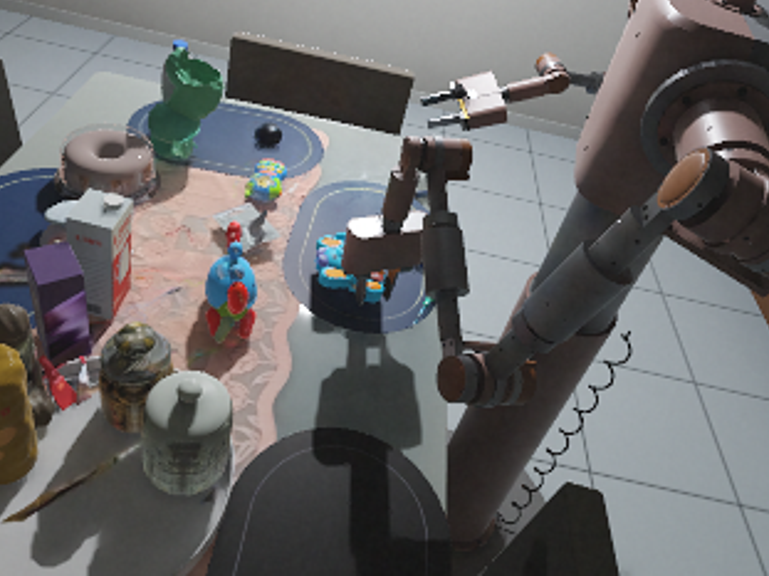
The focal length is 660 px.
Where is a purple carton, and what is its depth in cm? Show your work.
Position in the image: (60, 273)
Opposite edges: (32, 308), (86, 298)
Apparent span = √((86 − 32)² + (308 − 298)²) = 55 px
Actual span ≈ 7.4 cm
Depth = focal length × actual span / apparent span = 660 × 7.4 / 55 = 88.8 cm
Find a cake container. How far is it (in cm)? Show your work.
Position in the image: (97, 166)
Opposite edges: (59, 160), (152, 160)
Apparent span = 152 − 59 = 93 px
Actual span ≈ 16.7 cm
Depth = focal length × actual span / apparent span = 660 × 16.7 / 93 = 118.5 cm
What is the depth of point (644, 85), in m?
0.856
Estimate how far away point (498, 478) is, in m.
1.476
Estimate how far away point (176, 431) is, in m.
0.787
